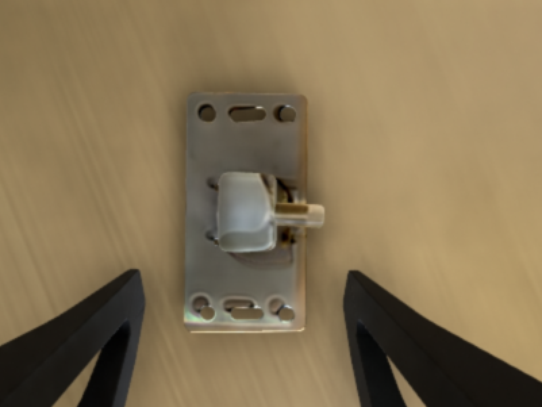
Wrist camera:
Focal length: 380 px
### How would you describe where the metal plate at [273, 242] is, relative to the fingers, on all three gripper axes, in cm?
0.9 cm to the right, 1.2 cm up, 0.5 cm forward

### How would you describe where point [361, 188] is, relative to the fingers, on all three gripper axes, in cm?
3.9 cm to the right, 1.9 cm up, 2.7 cm forward

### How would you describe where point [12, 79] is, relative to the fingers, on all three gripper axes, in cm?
7.8 cm to the left, 5.0 cm up, 4.7 cm forward

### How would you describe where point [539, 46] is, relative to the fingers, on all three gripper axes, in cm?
10.0 cm to the right, 5.9 cm up, 5.2 cm forward

